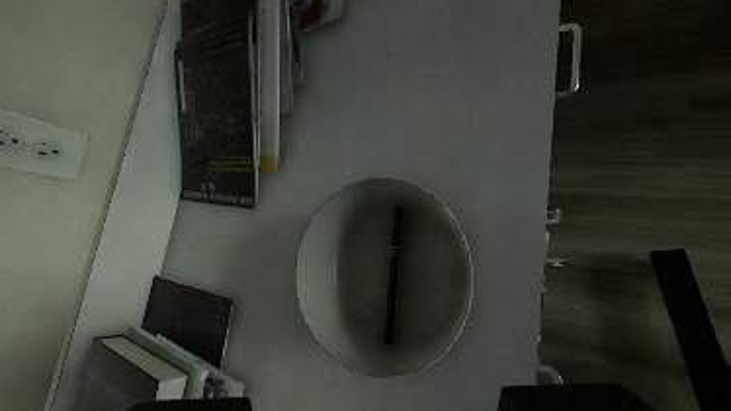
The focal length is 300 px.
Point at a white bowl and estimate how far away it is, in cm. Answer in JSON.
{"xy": [344, 306], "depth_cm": 32.2}
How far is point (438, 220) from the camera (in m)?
0.290
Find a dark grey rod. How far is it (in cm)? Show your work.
Pixel: (389, 325)
Edges: (387, 344), (394, 256)
Size in the image = √((394 − 387)² + (344 − 256)²) = 88 px
Real size ≈ 8.3 cm
Distance from the camera = focal length × real size / size in the image = 300 × 8.3 / 88 = 28.3 cm
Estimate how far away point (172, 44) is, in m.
0.527
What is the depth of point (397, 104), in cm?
36.2
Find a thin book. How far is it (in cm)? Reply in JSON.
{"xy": [139, 333], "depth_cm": 45.4}
